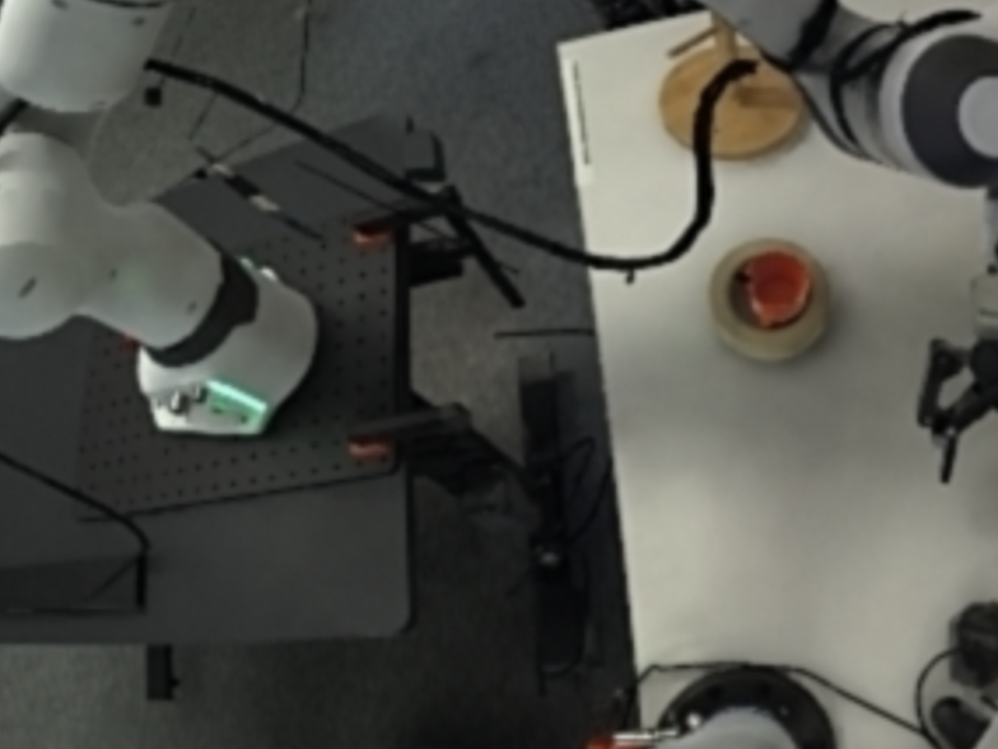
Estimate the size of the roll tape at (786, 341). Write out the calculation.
Real span ≈ 11.3 cm
Opposite edges: (708, 299), (829, 299)
Span in pixels = 829 - 708 = 121 px
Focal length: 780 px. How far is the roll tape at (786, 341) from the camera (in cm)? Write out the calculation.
Depth = focal length * real span / span in pixels = 780 * 11.3 / 121 = 72.8 cm
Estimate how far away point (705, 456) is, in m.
0.69
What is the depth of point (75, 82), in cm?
37.8
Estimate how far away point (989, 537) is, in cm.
59.8
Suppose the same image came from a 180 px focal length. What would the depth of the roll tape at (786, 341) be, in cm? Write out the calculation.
Depth = focal length * real span / span in pixels = 180 * 11.3 / 121 = 16.8 cm
